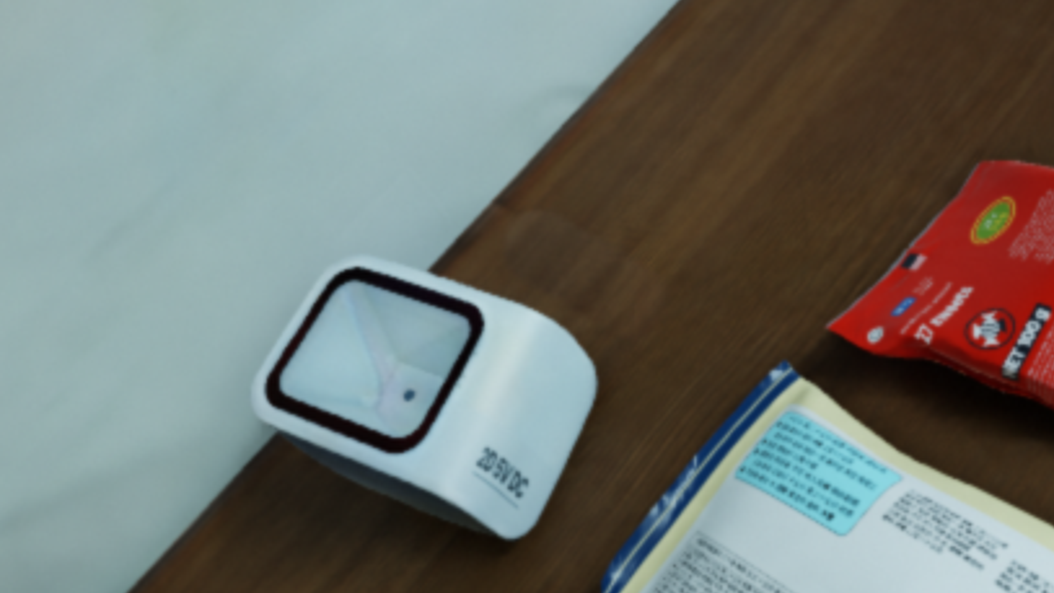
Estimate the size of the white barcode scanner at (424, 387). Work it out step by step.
Real size ≈ 13.9 cm
Opposite edges: (285, 329), (572, 449)
Size in the image = √((572 − 285)² + (449 − 329)²) = 311 px
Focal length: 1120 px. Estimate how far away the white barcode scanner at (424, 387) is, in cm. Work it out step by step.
Distance from the camera = focal length × real size / size in the image = 1120 × 13.9 / 311 = 50.1 cm
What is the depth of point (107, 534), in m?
0.559
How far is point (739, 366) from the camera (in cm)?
49.2
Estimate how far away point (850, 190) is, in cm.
53.0
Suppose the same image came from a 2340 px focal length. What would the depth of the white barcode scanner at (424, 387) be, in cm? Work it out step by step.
Distance from the camera = focal length × real size / size in the image = 2340 × 13.9 / 311 = 104.6 cm
